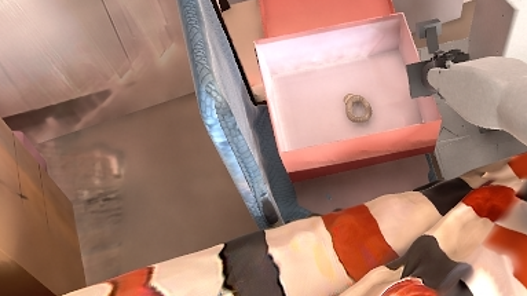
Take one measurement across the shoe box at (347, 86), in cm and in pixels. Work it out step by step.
Actual size ≈ 32.6 cm
Edge pixels: (334, 24), (365, 166)
Size in the image = sqrt((365 - 334)^2 + (166 - 24)^2) = 145 px
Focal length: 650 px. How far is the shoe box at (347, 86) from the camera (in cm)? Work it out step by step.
Depth = focal length * actual size / size in the image = 650 * 32.6 / 145 = 146.1 cm
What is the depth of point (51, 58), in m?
1.869
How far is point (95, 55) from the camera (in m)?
1.906
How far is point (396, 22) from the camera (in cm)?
142.0
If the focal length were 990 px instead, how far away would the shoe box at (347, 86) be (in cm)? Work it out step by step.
Depth = focal length * actual size / size in the image = 990 * 32.6 / 145 = 222.6 cm
